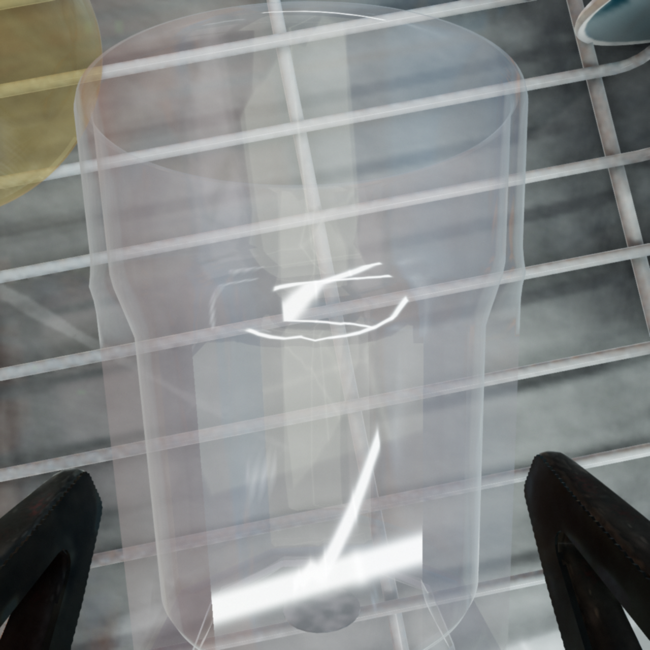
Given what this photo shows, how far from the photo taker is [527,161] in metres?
0.16

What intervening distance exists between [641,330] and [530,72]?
3.58 inches

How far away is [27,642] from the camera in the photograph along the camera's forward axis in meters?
0.08

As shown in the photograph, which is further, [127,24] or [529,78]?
[127,24]

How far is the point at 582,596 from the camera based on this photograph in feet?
0.28

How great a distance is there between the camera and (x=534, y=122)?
0.529 ft

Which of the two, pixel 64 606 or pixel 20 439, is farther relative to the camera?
pixel 20 439

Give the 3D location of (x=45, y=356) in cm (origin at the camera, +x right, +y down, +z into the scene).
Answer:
(-8.8, 1.0, 15.5)

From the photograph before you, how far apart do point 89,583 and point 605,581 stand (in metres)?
0.14

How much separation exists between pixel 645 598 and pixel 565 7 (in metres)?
0.18

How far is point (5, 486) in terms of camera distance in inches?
5.96

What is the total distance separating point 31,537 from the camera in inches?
2.99

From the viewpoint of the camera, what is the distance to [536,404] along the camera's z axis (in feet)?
0.51

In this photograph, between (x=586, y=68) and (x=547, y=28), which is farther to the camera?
(x=547, y=28)

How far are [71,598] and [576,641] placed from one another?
0.09 meters

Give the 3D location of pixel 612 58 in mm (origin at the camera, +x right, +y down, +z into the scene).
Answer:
(95, -88, 163)

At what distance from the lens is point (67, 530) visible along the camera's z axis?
0.09m

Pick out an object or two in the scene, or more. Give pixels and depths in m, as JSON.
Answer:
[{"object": "clear cup", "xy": [266, 216], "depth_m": 0.055}, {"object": "white dish rack", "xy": [591, 63], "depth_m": 0.136}]
